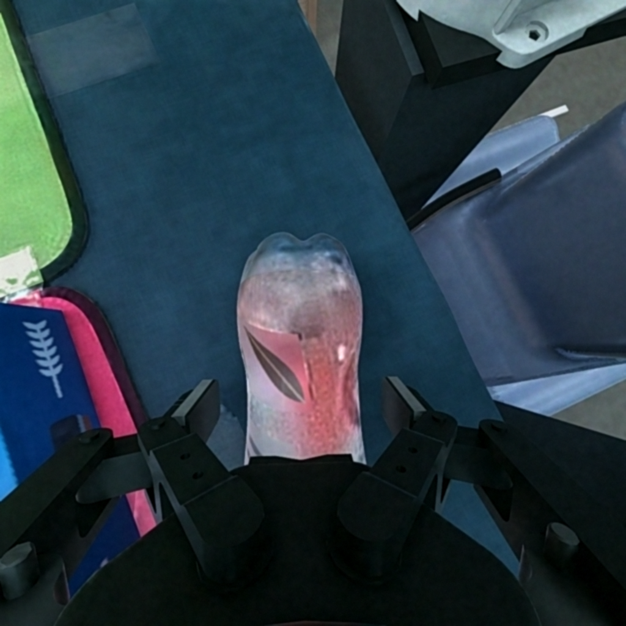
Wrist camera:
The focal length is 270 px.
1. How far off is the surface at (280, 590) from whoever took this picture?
48 millimeters
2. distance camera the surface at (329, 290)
119 millimeters
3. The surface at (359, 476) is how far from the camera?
62 millimeters
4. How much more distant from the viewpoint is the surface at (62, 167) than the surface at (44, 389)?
42 millimeters
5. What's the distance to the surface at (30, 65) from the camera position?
190 millimeters
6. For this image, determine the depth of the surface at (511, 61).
192 millimeters
